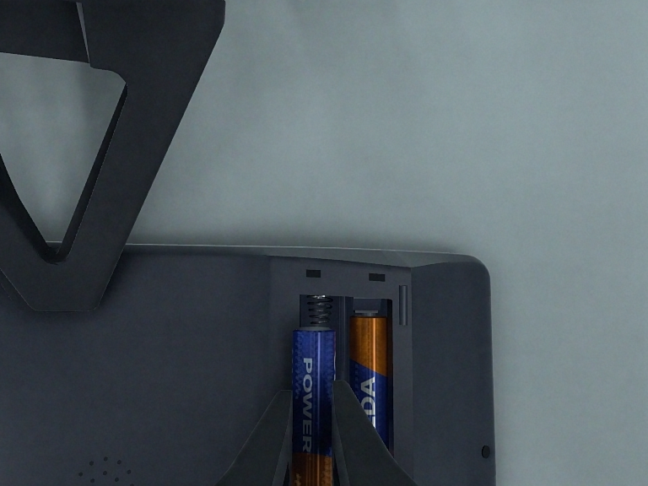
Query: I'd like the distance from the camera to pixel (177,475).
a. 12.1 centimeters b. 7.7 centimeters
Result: a.
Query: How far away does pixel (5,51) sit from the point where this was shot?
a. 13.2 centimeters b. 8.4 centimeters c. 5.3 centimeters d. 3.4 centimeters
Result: b.
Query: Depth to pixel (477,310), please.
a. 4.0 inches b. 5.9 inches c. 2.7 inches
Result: b.
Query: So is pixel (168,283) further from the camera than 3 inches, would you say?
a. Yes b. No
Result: a.
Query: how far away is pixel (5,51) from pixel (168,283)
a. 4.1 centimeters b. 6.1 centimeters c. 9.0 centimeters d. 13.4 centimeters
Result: b.
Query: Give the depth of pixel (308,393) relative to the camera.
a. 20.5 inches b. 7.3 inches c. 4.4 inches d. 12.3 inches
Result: c.
